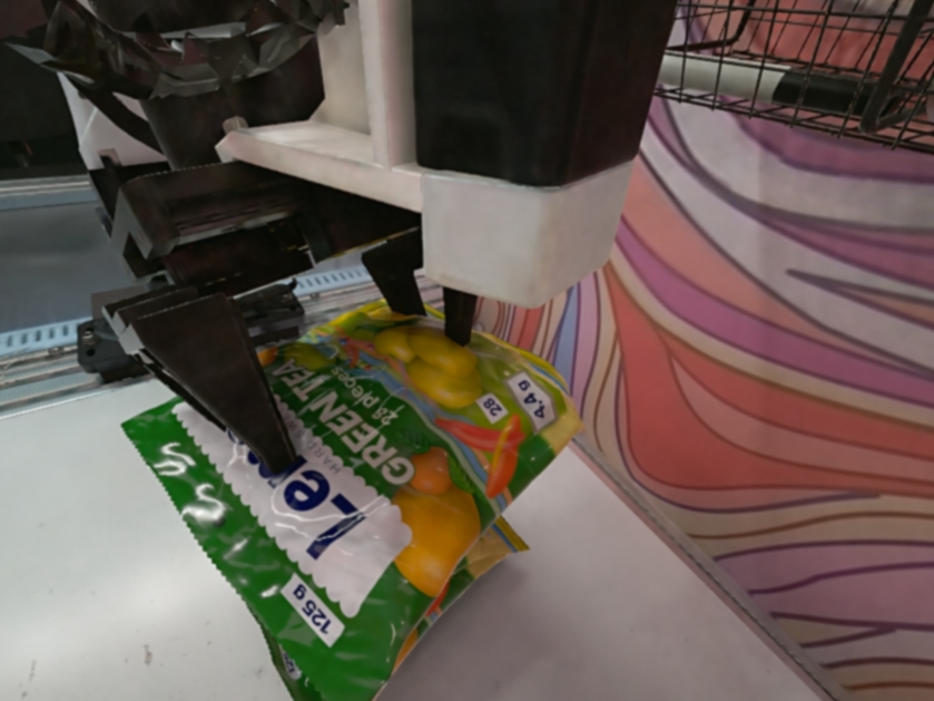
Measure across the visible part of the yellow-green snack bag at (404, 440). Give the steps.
Physical size ≈ 13.0 cm
Opposite edges: (229, 582), (520, 347)
Apparent size = √((520 - 229)² + (582 - 347)²) = 374 px
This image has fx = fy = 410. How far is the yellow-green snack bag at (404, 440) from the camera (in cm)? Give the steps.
Depth = focal length · physical size / apparent size = 410 · 13.0 / 374 = 14.3 cm
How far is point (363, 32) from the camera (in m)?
0.064
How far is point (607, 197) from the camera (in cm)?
7.2
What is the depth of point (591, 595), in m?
0.270
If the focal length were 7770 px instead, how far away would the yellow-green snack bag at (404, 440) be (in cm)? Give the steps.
Depth = focal length · physical size / apparent size = 7770 · 13.0 / 374 = 270.1 cm
